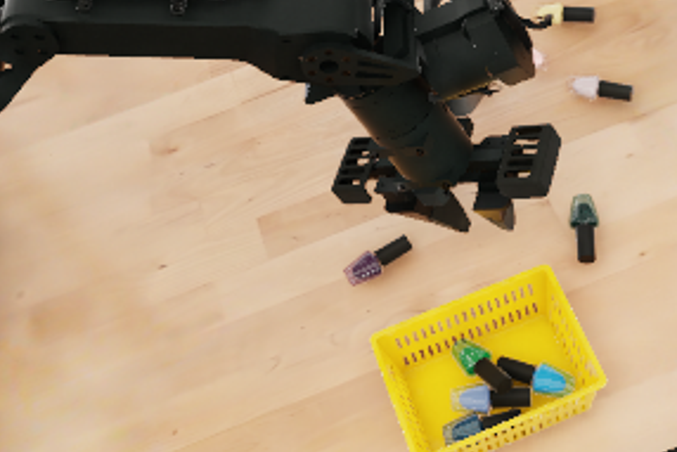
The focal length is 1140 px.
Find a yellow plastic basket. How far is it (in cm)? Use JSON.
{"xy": [410, 389], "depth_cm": 90.8}
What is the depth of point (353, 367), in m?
0.933
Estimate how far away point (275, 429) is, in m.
0.911
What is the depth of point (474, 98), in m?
0.861
